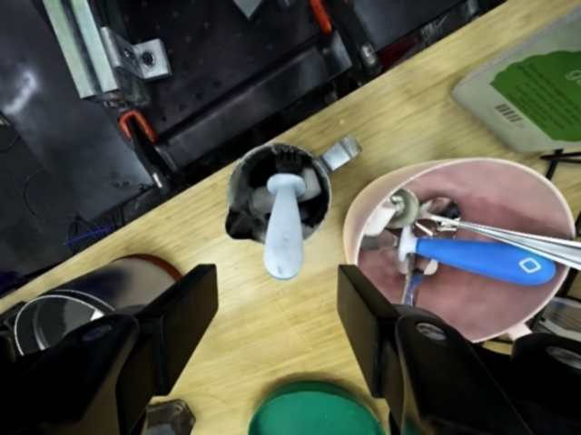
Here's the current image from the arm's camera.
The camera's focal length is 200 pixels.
[request] To get my fingers lined up with the blue handled utensil located at (x=532, y=265), which way and how far do I move sideways (m)? Roughly is fine. Just the number. Positive means right.
[reply] 0.15
[request] Does aligning the hand with the round steel spoon located at (x=564, y=254) involve moving right? (Y/N)
[reply] Y
[request] Required end-effector translation to the black wire rack located at (x=551, y=170) (m)? Roughly is fine. Just the number. Use signs: + is right and up and forward.
[reply] (0.25, 0.06, 0.10)
